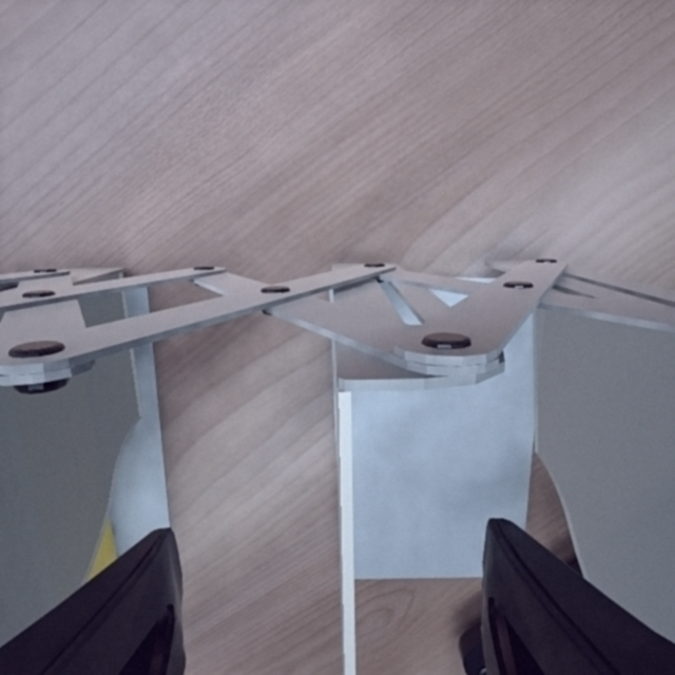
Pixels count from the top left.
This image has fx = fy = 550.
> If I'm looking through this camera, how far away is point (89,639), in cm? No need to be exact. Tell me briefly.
Roughly 6cm.
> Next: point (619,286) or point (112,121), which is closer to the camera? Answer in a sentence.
Point (619,286) is the nearer one.
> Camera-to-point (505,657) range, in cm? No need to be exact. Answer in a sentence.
Point (505,657) sits about 9cm away.
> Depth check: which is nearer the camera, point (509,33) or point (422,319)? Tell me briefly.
Point (422,319), I think.
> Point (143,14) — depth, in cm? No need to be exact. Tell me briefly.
Maybe 20cm.
